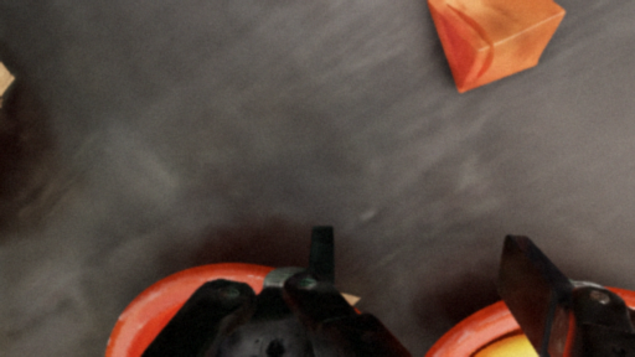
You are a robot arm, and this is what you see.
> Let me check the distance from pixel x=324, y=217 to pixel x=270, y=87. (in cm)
8.5 cm.
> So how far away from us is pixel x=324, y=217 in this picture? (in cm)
29.3 cm.
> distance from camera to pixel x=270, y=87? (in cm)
26.7 cm.
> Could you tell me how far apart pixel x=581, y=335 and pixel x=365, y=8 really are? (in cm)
19.6 cm.
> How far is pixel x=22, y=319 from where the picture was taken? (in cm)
34.1 cm.
